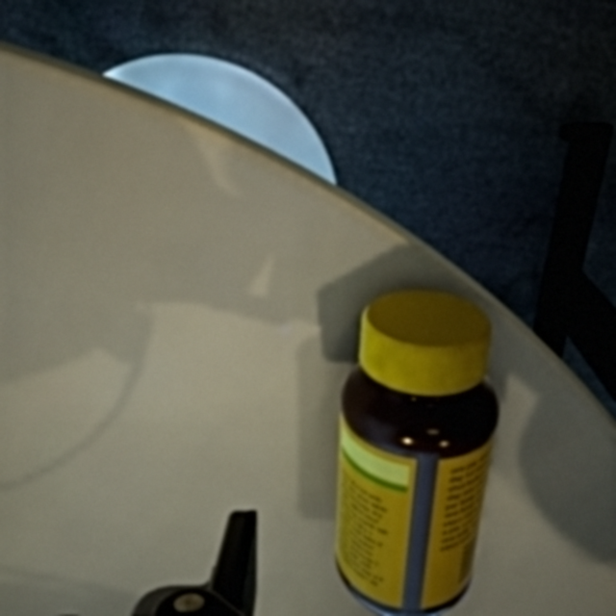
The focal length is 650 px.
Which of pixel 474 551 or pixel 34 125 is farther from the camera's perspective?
pixel 474 551

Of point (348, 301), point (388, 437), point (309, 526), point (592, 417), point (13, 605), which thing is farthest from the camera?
point (13, 605)

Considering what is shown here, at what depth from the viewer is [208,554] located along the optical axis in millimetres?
276

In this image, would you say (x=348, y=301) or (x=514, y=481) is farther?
(x=514, y=481)

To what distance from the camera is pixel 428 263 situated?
21.4 cm

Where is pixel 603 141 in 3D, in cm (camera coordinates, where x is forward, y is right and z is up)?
(120.2, 54.6, 30.6)

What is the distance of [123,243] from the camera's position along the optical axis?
21.1 cm

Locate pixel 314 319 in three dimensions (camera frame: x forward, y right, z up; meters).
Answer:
(0.224, 0.002, -0.004)

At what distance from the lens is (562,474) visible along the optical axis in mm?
255

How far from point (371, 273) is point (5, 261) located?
0.121 metres

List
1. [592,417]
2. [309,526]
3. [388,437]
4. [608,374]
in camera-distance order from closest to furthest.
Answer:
1. [388,437]
2. [592,417]
3. [309,526]
4. [608,374]

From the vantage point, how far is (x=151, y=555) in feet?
0.905

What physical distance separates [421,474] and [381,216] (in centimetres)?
8.1

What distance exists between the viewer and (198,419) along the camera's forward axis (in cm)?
24.3

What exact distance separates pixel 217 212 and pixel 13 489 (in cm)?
14.5

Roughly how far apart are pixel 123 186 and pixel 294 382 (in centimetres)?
9.0

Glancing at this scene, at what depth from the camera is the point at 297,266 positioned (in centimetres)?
21.5

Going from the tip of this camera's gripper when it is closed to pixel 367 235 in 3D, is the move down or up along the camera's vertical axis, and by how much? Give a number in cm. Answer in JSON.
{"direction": "up", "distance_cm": 7.7}

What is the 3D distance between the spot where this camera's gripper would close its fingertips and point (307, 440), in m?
0.091

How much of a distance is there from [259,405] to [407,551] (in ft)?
0.239

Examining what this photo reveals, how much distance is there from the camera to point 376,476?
7.76 inches

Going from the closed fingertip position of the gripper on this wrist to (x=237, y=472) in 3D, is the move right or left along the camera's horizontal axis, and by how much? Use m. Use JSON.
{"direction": "left", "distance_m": 0.059}

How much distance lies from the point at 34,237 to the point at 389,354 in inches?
4.73

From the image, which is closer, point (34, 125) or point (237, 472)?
point (34, 125)

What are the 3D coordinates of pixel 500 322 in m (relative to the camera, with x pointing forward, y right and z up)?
(0.224, 0.066, -0.005)

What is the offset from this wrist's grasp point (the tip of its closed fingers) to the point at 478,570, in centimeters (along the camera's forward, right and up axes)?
(11.7, 4.2, -5.8)

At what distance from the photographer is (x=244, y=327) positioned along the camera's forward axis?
225 millimetres
